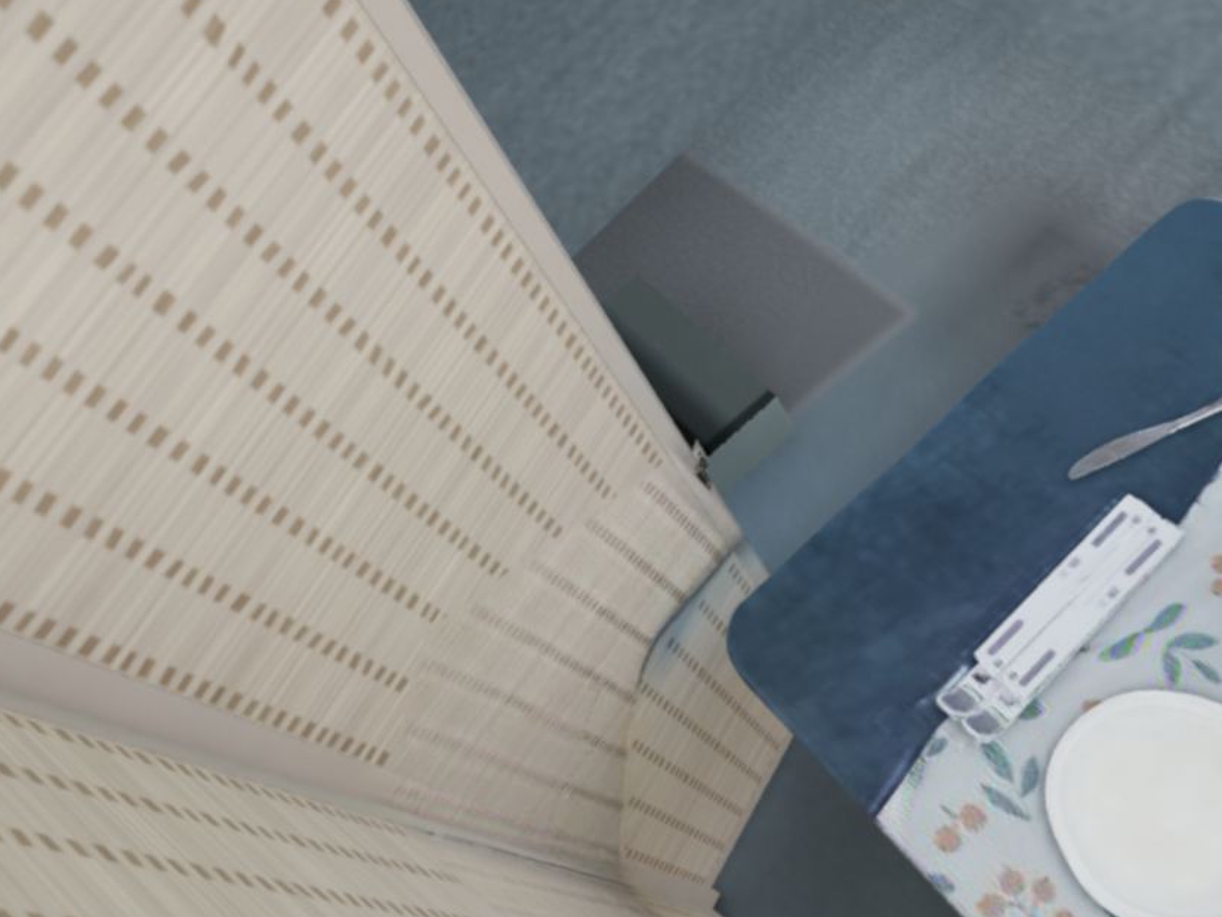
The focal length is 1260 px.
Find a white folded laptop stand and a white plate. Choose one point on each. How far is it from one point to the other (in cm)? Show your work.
White folded laptop stand: pixel (1039, 618), depth ≈ 118.5 cm
White plate: pixel (1151, 815), depth ≈ 109.2 cm
Offset in the image plane ≈ 16.7 cm
Depth offset = 118.5 − 109.2 = 9.3 cm
Distance = √(offset in the image plane² + depth offset²) = √(16.7² + 9.3²) = 19.1 cm
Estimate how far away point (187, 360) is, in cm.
80.1
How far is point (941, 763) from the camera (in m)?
1.171
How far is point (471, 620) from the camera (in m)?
1.147
